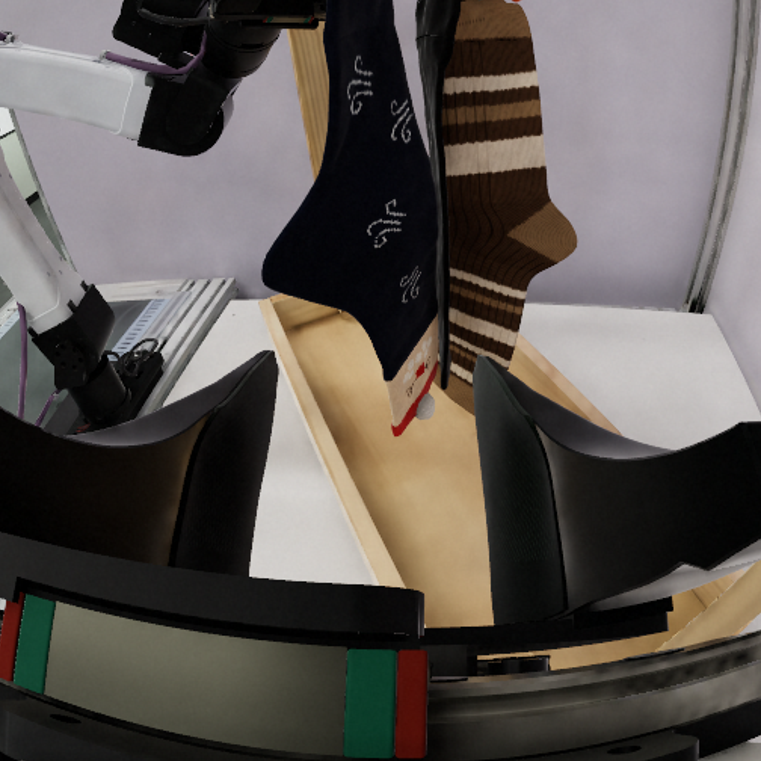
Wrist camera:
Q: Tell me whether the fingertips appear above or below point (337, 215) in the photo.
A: below
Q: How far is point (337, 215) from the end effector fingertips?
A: 73 millimetres
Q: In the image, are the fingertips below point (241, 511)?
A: no
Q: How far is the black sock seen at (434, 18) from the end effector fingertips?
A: 168 millimetres
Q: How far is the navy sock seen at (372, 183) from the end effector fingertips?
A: 89 millimetres
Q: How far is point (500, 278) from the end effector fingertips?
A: 221 millimetres
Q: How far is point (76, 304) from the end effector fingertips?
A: 416 millimetres
